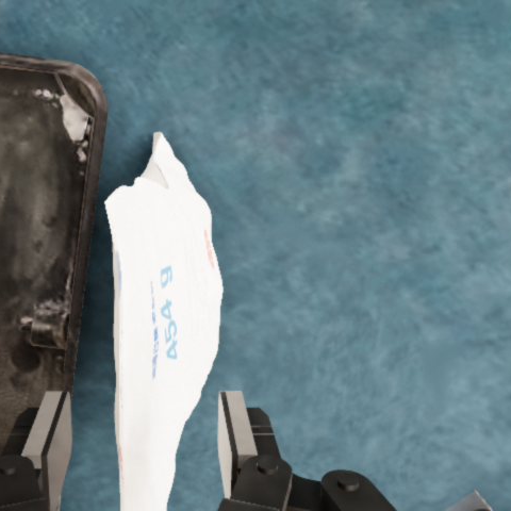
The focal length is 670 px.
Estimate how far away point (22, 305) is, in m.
0.360
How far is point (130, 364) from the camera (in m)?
0.200
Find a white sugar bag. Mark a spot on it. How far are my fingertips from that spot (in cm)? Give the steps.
Where the fingertips would meet: pixel (143, 425), depth: about 20.5 cm
White sugar bag: pixel (151, 319), depth: about 23.2 cm
Forward = object depth - fingertip depth = 23.2 - 20.5 = 2.7 cm
Right of the fingertips: about 0.2 cm
Down from the fingertips: about -3.0 cm
Total distance = sqrt(forward^2 + right^2 + down^2) = sqrt(2.7^2 + 0.2^2 + (-3.0)^2) = 4.0 cm
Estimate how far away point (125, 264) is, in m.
0.185
